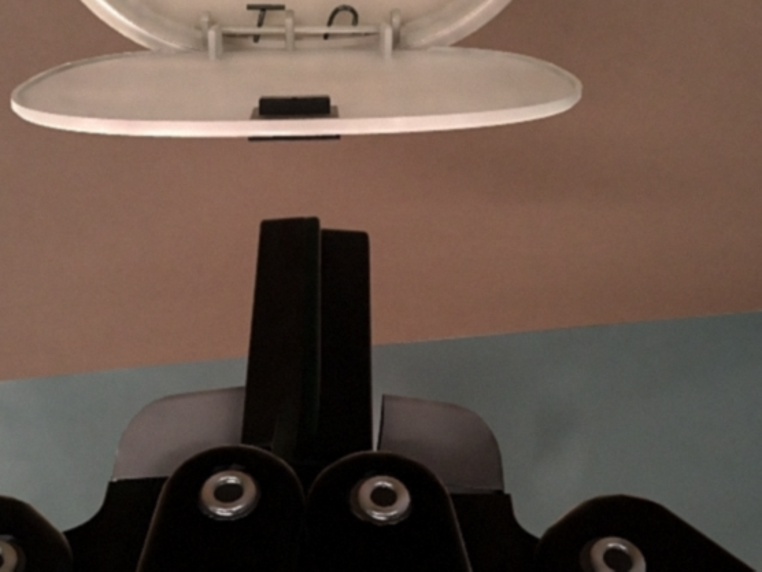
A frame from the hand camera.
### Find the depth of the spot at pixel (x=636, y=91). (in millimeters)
447 mm

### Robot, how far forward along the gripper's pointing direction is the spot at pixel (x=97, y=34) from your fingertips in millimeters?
293 mm

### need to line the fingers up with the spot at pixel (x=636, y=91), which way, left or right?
Right

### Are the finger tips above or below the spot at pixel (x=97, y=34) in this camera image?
Below

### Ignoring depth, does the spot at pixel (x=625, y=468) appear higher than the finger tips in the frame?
No

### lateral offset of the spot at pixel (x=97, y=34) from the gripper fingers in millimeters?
92 mm left

